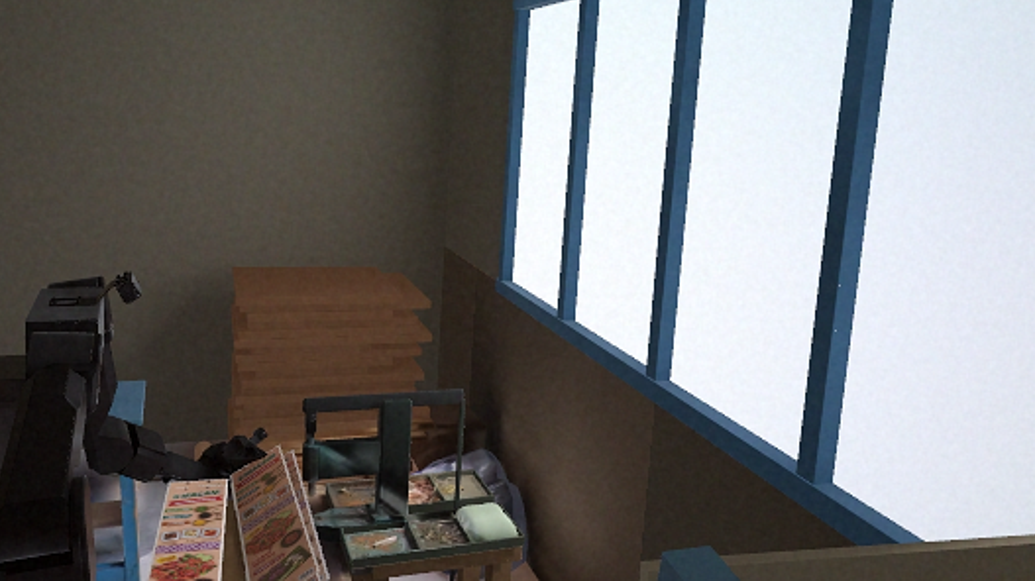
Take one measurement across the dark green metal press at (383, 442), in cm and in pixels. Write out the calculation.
Actual span ≈ 27.9 cm
Endpoints: (381, 392), (388, 521)
Span in the image = √((388 - 381)² + (521 - 392)²) = 129 px
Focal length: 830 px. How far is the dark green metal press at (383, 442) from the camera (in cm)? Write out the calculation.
Depth = focal length · actual span / span in the image = 830 · 27.9 / 129 = 179.5 cm
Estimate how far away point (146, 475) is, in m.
1.925
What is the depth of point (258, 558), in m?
1.623
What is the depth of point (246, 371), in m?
3.135
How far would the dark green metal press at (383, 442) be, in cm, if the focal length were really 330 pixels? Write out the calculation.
Depth = focal length · actual span / span in the image = 330 · 27.9 / 129 = 71.4 cm
